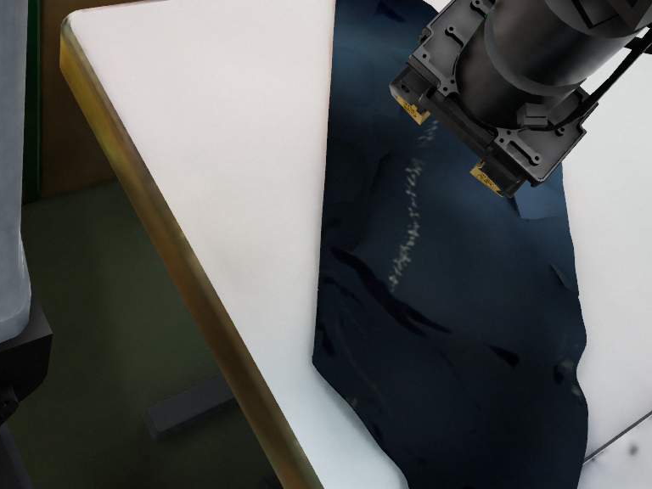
Along the camera's viewing axis, pixel (541, 132) is 40.0 centimeters out.
Between pixel (27, 184) and pixel (435, 205), the object deeper in the scene is pixel (27, 184).
The photo places pixel (155, 438) at a depth of 117.2 centimeters.
Comparing how far pixel (413, 177) and pixel (488, 7) are from the camera, the nearer is pixel (488, 7).
The scene depth at pixel (354, 137) is 55.3 centimeters.
